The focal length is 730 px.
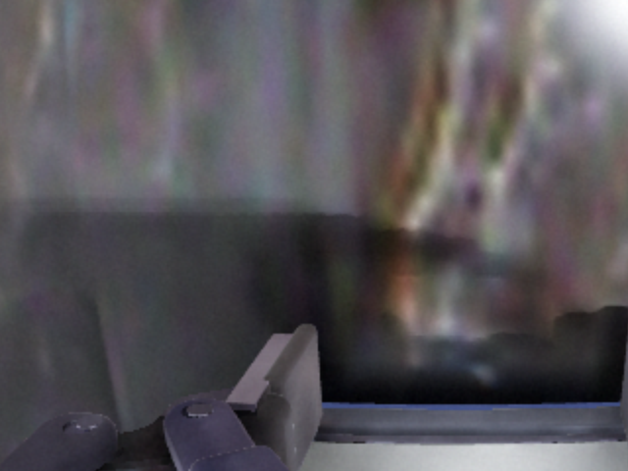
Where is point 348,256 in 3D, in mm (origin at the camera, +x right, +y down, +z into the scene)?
(8, 5, 163)

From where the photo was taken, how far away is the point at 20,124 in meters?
0.173

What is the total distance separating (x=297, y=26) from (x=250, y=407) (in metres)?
0.081

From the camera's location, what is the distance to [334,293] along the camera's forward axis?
0.165m

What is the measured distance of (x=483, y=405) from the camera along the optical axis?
16.2 cm

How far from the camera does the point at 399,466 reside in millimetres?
152

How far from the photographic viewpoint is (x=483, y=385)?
0.163 metres

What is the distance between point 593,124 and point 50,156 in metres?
0.128

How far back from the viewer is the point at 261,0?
15.4cm

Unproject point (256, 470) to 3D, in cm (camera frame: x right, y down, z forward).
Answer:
(-0.8, 2.9, 8.9)

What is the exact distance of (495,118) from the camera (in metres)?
0.149

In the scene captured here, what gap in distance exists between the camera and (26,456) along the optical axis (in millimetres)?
104

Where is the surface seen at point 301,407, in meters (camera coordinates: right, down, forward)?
(-0.003, 0.034, 0.143)

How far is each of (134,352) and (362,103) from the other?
84mm

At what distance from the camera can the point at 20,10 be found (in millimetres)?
167
